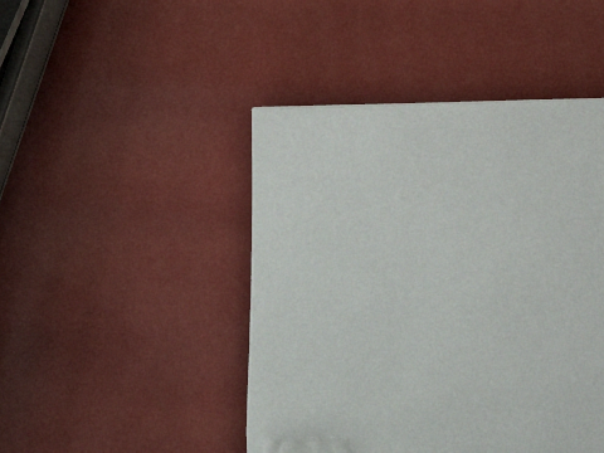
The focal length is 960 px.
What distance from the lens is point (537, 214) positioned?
3.81 inches

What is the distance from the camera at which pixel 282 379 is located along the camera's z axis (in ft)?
0.315

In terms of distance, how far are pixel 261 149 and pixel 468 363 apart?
0.030 metres

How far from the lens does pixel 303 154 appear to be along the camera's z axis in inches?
3.78

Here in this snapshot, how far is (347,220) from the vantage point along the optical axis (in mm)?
96

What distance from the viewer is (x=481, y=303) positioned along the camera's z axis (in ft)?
0.318

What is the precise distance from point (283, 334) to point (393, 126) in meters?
0.023

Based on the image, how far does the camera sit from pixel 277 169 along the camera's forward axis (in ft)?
0.315

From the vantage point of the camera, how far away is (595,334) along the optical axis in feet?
0.320

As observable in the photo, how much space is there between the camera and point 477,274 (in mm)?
97

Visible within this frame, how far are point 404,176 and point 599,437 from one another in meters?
0.033

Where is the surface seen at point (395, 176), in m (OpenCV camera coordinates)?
(0.009, -0.005, 0.096)

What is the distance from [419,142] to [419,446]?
0.100 feet

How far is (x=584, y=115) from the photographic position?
97 millimetres

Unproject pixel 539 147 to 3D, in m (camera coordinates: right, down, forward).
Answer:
(0.024, -0.008, 0.097)

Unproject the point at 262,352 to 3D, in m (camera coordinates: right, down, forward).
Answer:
(-0.004, 0.013, 0.096)

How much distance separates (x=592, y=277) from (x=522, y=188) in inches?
0.45

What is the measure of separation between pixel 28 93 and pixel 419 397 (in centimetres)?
4.9
